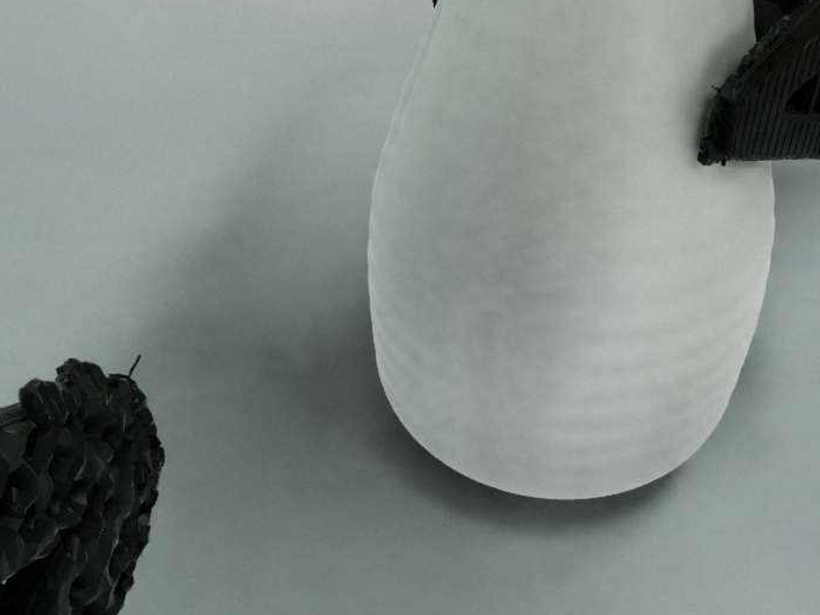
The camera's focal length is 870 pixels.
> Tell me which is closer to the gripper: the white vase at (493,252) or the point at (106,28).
That would be the white vase.
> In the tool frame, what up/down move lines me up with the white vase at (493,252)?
Shift 1.4 cm down.
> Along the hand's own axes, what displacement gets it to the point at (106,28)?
Move 20.2 cm left, 2.2 cm down and 36.0 cm forward.
